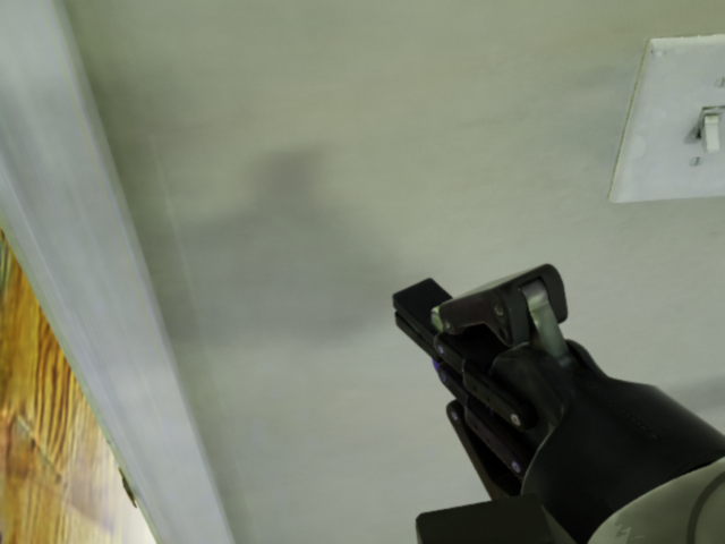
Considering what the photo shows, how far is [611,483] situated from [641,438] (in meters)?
0.019

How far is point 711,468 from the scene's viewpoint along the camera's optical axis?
0.848 feet

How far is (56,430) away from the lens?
193.5 cm

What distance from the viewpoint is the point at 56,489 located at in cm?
188.0

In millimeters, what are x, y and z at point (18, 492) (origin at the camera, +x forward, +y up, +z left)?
(1878, -350, 547)

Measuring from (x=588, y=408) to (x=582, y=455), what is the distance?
0.060 ft

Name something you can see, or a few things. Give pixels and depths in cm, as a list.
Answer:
- light switch toggle (706, 129): 58.0 cm

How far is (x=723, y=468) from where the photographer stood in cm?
25.4

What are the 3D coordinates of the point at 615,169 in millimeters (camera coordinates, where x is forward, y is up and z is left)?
(613, 53, -132)

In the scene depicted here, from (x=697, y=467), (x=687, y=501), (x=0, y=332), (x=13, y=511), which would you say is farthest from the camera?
(x=0, y=332)

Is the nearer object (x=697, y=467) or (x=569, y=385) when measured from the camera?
(x=697, y=467)

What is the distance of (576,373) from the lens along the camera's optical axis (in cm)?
43.7

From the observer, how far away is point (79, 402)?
1961mm

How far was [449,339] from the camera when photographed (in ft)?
1.617

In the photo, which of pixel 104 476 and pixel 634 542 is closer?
pixel 634 542

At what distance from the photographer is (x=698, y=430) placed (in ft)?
1.337

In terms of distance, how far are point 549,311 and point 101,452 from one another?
1576mm
